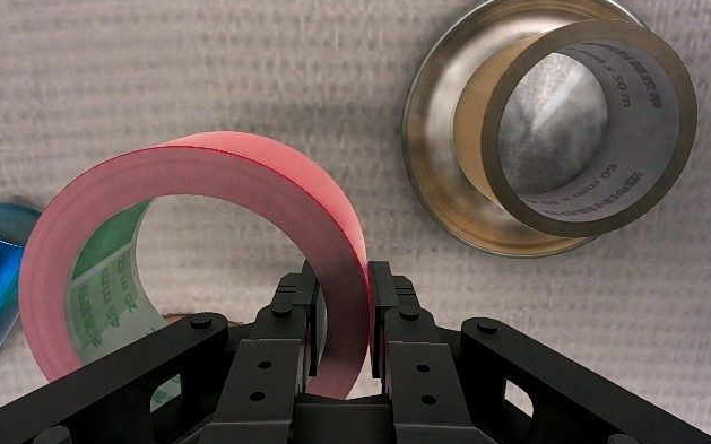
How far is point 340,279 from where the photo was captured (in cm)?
13.0

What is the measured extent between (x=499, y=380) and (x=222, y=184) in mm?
85

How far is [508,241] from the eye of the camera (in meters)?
0.26

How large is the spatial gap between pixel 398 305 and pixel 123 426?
67 millimetres

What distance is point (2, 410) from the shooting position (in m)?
0.08

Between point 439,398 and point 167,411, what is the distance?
2.64 inches

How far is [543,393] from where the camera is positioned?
0.09 metres

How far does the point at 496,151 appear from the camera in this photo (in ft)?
0.64

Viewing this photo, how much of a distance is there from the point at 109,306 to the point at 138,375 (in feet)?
0.26

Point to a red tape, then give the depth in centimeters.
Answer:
(69, 298), 13.4 centimeters

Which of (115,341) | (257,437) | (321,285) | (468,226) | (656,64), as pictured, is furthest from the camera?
(468,226)

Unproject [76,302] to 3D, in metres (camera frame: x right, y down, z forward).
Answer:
(-0.084, 0.024, 0.138)

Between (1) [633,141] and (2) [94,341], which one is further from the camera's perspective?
(1) [633,141]

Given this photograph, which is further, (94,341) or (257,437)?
(94,341)

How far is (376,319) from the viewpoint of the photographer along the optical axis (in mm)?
122

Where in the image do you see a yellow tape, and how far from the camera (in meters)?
(632, 71), 0.207 meters

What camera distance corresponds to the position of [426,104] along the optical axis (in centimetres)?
24.3

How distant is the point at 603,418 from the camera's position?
80mm

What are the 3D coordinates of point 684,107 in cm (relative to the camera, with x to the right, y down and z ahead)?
(13.7, -4.7, 19.1)
